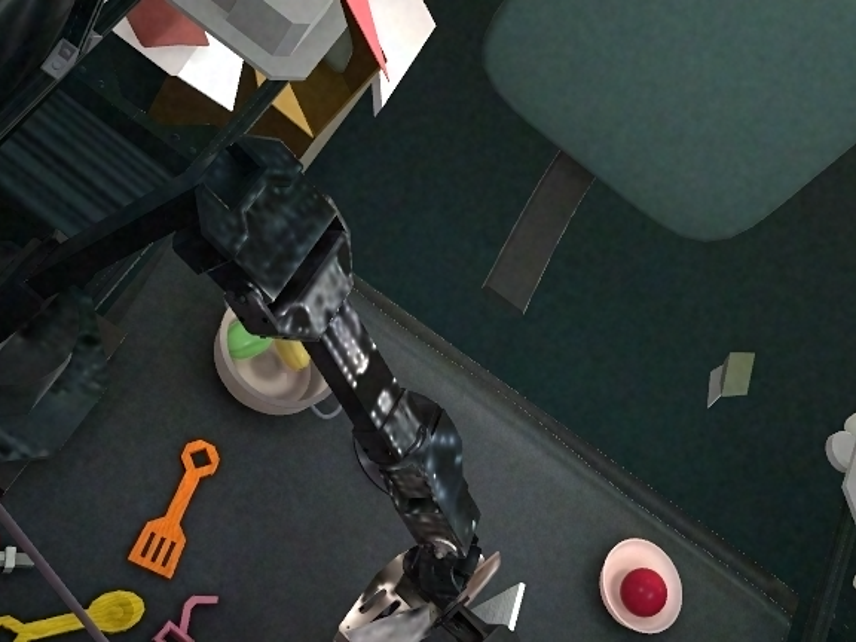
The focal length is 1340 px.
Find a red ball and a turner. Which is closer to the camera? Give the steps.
Red ball: at (639, 589), depth ~ 139.8 cm
Turner: at (159, 544), depth ~ 119.8 cm
Depths: 119.8 < 139.8
Closer: turner
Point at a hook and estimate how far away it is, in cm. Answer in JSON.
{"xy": [182, 632], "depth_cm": 117.1}
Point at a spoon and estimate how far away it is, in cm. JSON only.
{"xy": [124, 607], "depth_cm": 116.1}
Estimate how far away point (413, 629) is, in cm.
112.0
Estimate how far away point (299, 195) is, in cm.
89.0
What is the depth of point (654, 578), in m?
1.407
